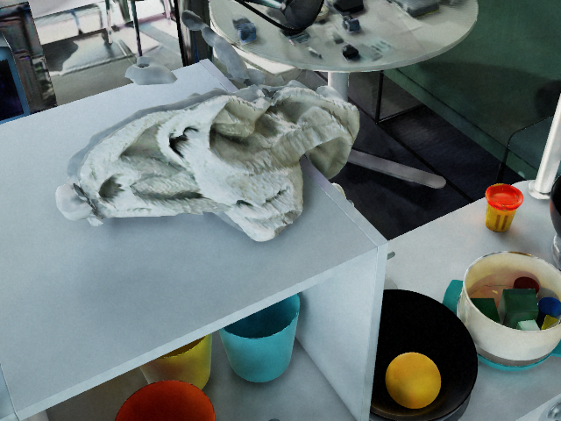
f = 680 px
Distance of the small yellow container at pixel <499, 218> from the lens, in cm? 96.4 cm
Tell me the distance between pixel <475, 390> and the yellow ball at pixel <415, 388>. Use cm. 8.5 cm
Measure the straight-line distance from pixel <425, 378> to the small yellow container at pixel <499, 218>. Use cm. 30.4 cm
Which object has the greater depth, the yellow ball at pixel <415, 388> or pixel <106, 294>? The yellow ball at pixel <415, 388>
